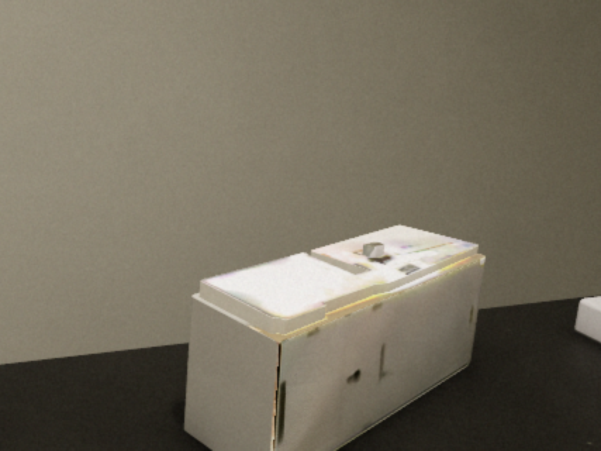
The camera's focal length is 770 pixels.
<question>Depth of the socket strip near (600, 316) from the viewer?
1) 61.6 cm
2) 108.1 cm
3) 35.1 cm
4) 189.8 cm</question>
<answer>1) 61.6 cm</answer>
<question>How far is the socket strip near (600, 316) away from point (117, 50)?
1) 179.8 cm
2) 108.3 cm</question>
<answer>2) 108.3 cm</answer>
<question>Looking at this photo, what's the depth of the white box near (376, 324)?
1) 43.6 cm
2) 66.4 cm
3) 101.1 cm
4) 154.0 cm</question>
<answer>1) 43.6 cm</answer>
<question>Depth of point (480, 190) from the viewer?
1) 308.4 cm
2) 195.3 cm</question>
<answer>2) 195.3 cm</answer>
<question>Which is farther away in this picture, point (467, 412) or point (214, 346)?
1) point (214, 346)
2) point (467, 412)</question>
<answer>2) point (467, 412)</answer>
